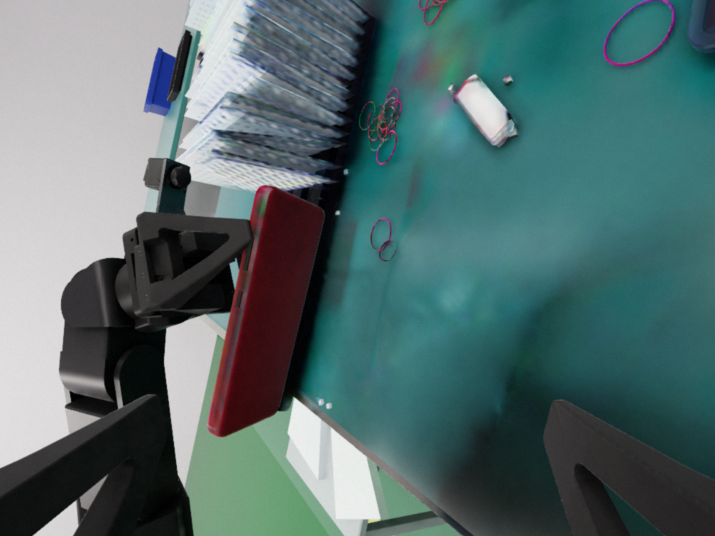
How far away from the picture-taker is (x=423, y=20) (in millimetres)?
382

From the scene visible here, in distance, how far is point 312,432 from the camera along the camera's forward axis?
3.292 feet

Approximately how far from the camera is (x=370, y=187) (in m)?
0.407

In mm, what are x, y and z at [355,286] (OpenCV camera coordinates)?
(-2, 19, 398)

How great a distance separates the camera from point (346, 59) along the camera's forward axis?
1.444ft

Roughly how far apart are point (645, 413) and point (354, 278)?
0.865ft

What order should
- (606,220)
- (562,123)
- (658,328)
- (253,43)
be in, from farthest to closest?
1. (253,43)
2. (562,123)
3. (606,220)
4. (658,328)

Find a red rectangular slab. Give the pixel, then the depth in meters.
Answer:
(268, 264), 0.273 meters

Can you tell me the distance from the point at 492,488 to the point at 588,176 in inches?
7.31

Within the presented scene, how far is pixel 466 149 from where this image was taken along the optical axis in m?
0.303

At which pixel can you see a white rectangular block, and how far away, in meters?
(488, 110), 0.276 meters

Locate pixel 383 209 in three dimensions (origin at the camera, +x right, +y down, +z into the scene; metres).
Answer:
(0.024, -0.055, 0.382)

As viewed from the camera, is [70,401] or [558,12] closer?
[558,12]

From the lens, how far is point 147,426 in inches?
3.85

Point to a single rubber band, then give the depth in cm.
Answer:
(612, 63), 21.9 cm

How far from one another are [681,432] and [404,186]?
256 mm

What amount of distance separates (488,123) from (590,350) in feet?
0.522

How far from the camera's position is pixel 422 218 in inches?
13.04

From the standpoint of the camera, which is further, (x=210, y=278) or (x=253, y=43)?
(x=253, y=43)

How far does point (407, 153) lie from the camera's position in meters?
0.365
